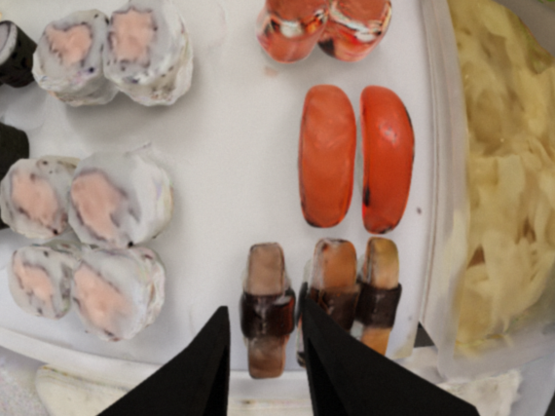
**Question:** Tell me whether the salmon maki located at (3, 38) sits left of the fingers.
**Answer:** yes

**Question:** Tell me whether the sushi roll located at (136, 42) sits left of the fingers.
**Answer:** yes

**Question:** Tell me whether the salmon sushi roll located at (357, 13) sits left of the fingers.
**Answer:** no

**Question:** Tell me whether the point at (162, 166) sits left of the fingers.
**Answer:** yes

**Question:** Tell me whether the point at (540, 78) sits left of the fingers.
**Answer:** no

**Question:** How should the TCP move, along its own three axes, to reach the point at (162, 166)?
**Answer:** left 4.9 cm, up 4.2 cm and forward 5.7 cm

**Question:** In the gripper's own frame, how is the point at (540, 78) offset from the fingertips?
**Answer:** right 18.6 cm, up 10.4 cm and forward 6.5 cm

